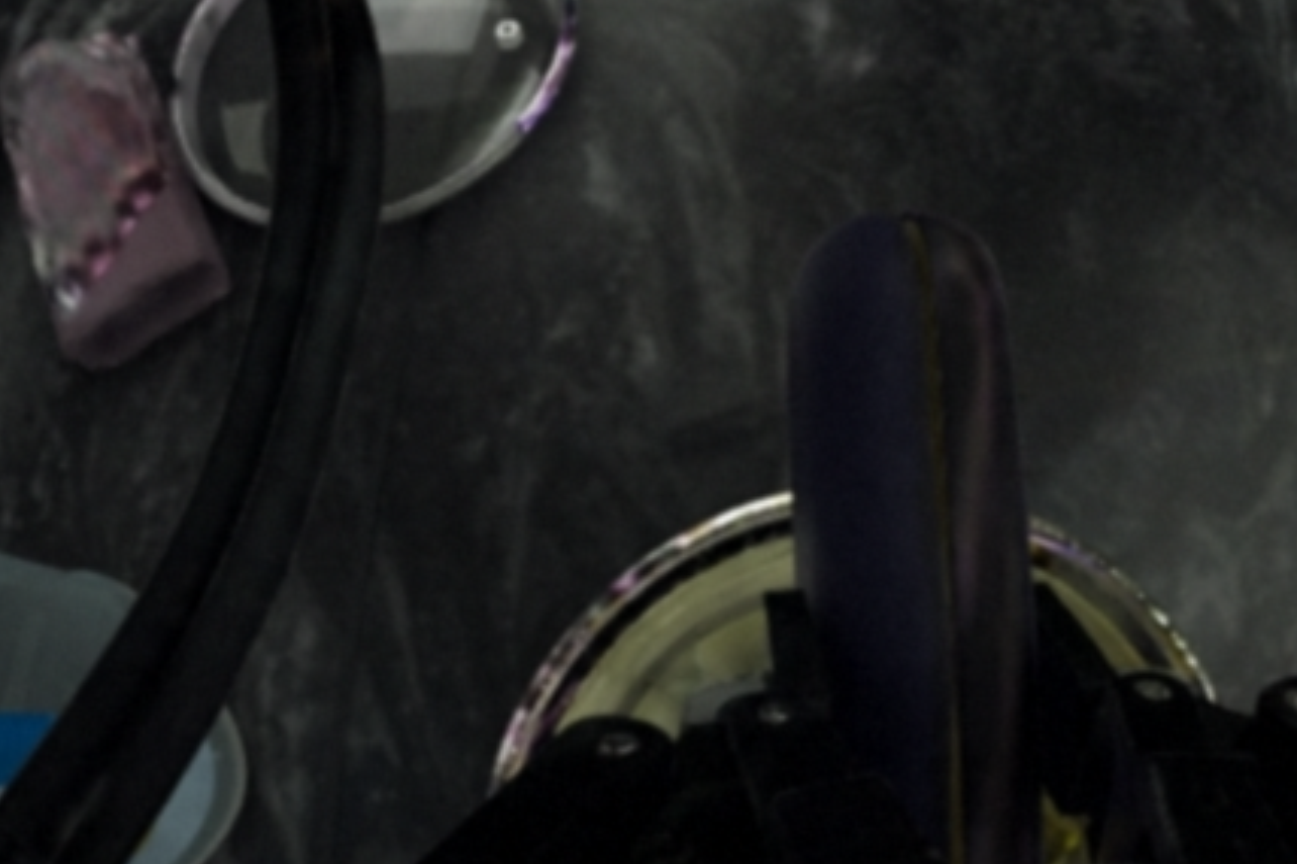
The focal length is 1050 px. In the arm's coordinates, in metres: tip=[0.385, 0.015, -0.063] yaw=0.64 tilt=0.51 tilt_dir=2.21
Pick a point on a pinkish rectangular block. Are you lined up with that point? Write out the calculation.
Pinkish rectangular block: pixel (137, 247)
Going straight down, the gripper lands at: (879, 651)
Gap right in the image ≈ -0.232 m
Gap up in the image ≈ 0.144 m
Image right, in the arm's axes = (cos(yaw), sin(yaw)) = (cos(0.64), sin(0.64)) = (0.802, 0.597)
Image up, in the arm's axes = (-sin(yaw), cos(yaw)) = (-0.597, 0.802)
Move = gap right × image right + gap up × image up = -0.232 × (0.802, 0.597) + 0.144 × (-0.597, 0.802) = (-0.272, -0.023) m
Goal = tip + move = (0.385, 0.015) + (-0.272, -0.023) = (0.113, -0.008) m
Distance to move = √((-0.272)² + (-0.023)²) = 0.273 m
Lined up (within 0.02 m)? 0.273 ≥ 0.02, so no
